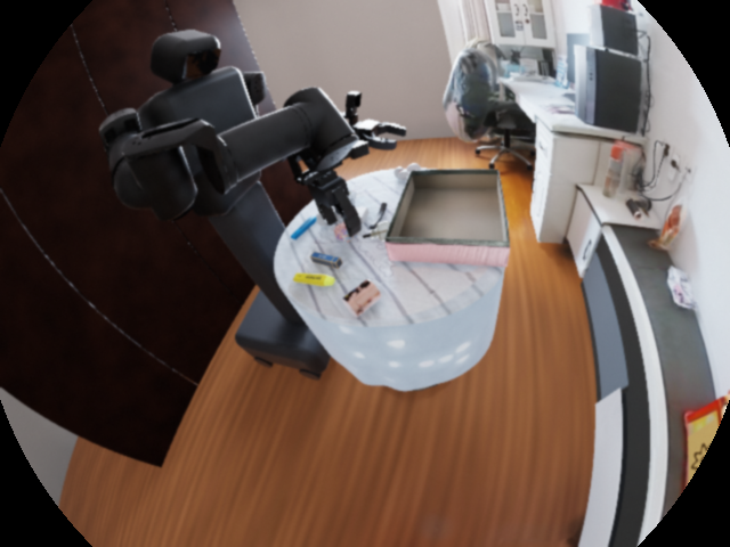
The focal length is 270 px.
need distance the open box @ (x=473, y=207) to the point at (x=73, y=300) 1503 mm or so.
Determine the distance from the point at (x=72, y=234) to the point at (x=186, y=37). I get 928 mm.
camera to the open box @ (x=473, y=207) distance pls 590 mm, roughly.
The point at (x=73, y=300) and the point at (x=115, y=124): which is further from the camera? It's the point at (x=73, y=300).
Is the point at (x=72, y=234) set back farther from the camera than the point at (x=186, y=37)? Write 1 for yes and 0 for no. 1
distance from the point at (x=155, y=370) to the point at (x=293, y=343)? About 824 mm, straight-line.
